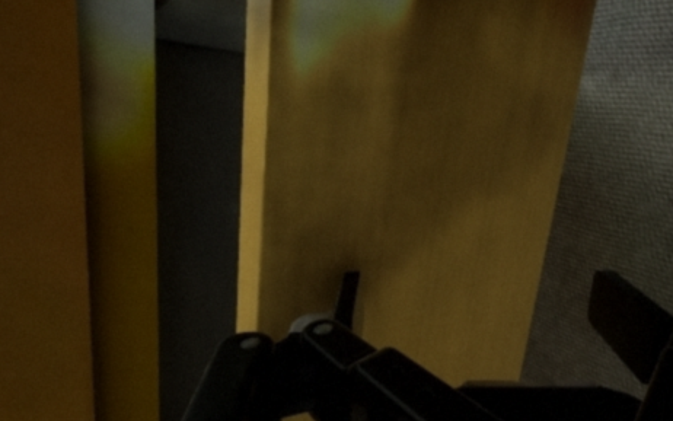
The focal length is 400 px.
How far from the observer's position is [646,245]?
422 millimetres

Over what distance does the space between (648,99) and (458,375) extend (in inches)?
15.90

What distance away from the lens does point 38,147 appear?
25.8cm

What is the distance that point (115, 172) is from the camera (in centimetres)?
30.5

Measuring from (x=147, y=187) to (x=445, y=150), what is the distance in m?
0.24

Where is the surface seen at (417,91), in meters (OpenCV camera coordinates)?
(0.032, -0.046, 0.155)

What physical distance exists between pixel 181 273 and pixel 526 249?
0.44m

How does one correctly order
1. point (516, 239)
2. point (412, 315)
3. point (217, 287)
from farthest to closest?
point (217, 287)
point (516, 239)
point (412, 315)

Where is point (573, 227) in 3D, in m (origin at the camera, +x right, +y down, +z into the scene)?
(0.308, 0.023, 0.489)

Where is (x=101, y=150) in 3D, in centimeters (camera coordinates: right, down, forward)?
(-15.8, -4.0, 29.7)

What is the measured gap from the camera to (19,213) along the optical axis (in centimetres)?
25.9

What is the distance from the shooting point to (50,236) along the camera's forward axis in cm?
27.0

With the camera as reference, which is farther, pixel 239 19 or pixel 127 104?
pixel 239 19

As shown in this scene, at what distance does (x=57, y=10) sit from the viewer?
0.25 meters

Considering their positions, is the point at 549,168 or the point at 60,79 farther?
the point at 60,79

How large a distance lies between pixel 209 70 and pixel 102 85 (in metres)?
0.23

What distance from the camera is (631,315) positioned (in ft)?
0.38

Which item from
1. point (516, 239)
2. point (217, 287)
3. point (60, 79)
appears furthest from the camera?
point (217, 287)

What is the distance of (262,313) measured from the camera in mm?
136

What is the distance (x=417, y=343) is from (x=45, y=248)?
234mm

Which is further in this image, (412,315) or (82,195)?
(82,195)

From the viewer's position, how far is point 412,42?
14.8 cm

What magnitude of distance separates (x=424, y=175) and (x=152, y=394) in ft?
1.03
